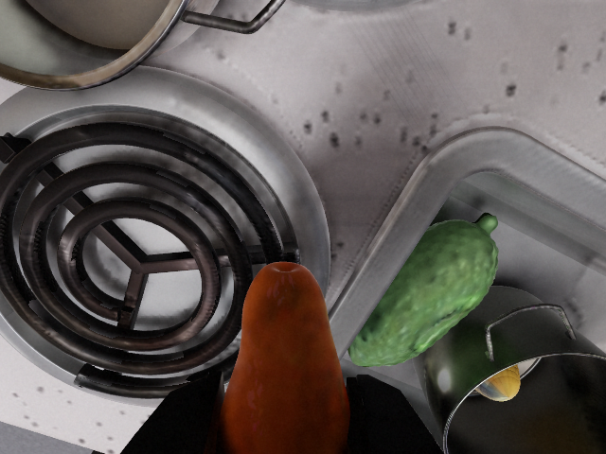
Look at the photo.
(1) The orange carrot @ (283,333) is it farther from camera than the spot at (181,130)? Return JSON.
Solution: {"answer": false}
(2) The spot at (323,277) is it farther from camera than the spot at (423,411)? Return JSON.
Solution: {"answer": false}
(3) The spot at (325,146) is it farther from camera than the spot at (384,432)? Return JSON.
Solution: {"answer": true}
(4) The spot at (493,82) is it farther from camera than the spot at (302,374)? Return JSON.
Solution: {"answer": true}
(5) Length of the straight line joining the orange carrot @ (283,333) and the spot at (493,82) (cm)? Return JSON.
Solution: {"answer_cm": 10.9}
